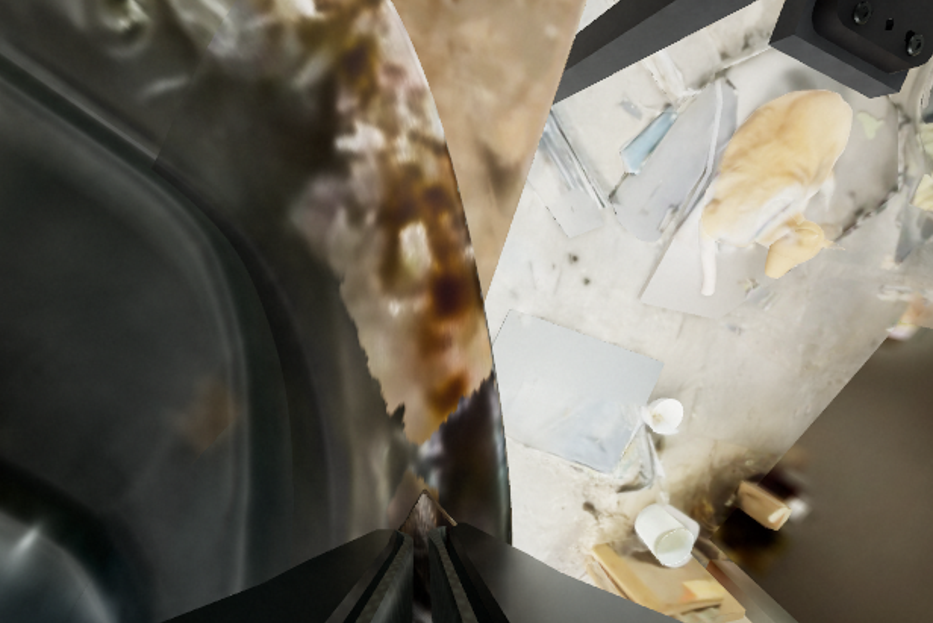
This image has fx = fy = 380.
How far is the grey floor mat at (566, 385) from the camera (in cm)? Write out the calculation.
Physical span ≈ 40.7 cm
Edge pixels: (543, 452), (585, 335)
Span in the image = √((585 - 543)² + (452 - 335)²) = 124 px
Distance = focal length · physical span / span in the image = 380 · 40.7 / 124 = 124.7 cm
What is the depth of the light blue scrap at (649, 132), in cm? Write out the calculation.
Physical span ≈ 19.3 cm
Edge pixels: (624, 170), (663, 112)
Span in the image = √((663 - 624)² + (170 - 112)²) = 70 px
Distance = focal length · physical span / span in the image = 380 · 19.3 / 70 = 104.8 cm
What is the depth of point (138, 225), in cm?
9.5
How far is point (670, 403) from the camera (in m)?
1.274
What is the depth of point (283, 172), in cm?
7.7
